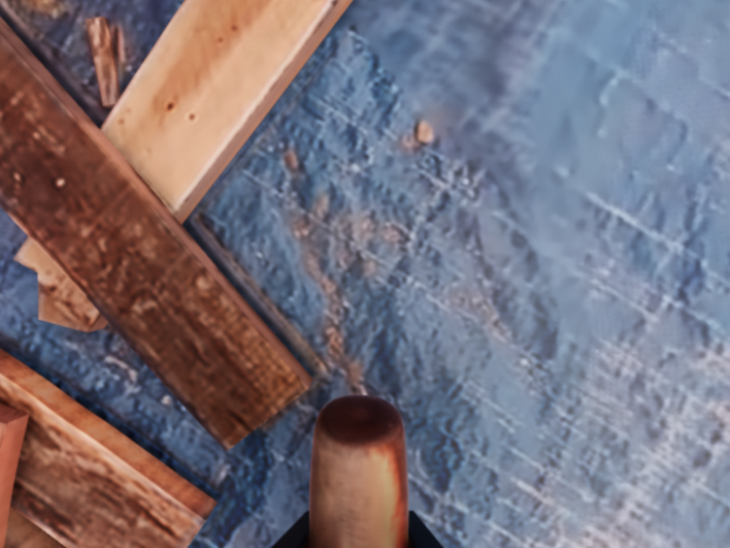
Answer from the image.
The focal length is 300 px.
Between the chisel @ x=341, y=474 and the pale wood strip @ x=172, y=141, which is further from where the shot was taken? -> I'd go with the pale wood strip.
Need depth of the dark weathered slat @ x=173, y=294 from the camera. Roughly is fine. -> 13 cm, roughly.
What is the distance between the camera and the spot at x=185, y=403? Roughly is fine. -> Depth: 14 cm.
